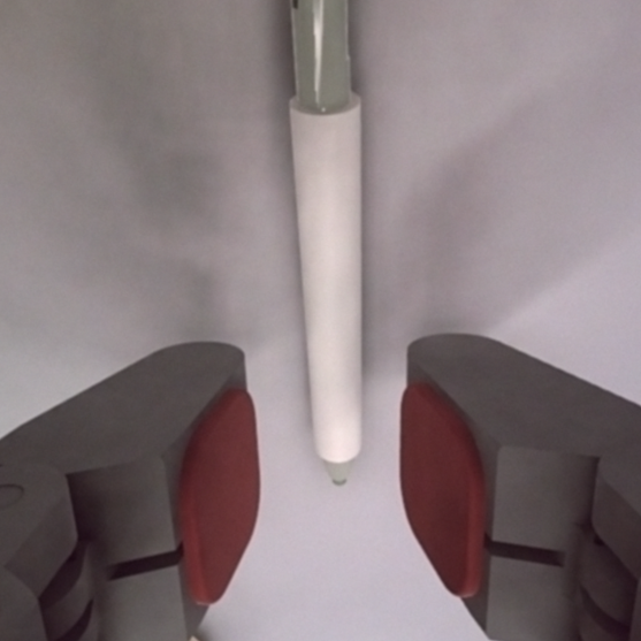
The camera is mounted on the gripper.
[INFO] the white marker pen seen at column 333, row 204 depth value (inches): 4.9
[INFO] range to the point at column 559, row 597 (inches): 3.8
[INFO] distant one of the point at column 200, row 102, the point at column 18, row 533: point at column 200, row 102
[INFO] which farther the point at column 163, row 617 vs the point at column 101, row 88: point at column 101, row 88
[INFO] range to the point at column 412, row 398 (inches): 4.6
[INFO] the point at column 540, row 40 depth (inches): 4.6
[INFO] the white marker pen seen at column 333, row 204 / the point at column 540, row 40 distance (inches): 1.8
[INFO] the point at column 163, row 617 to the point at column 200, row 102 dist (inches): 3.5
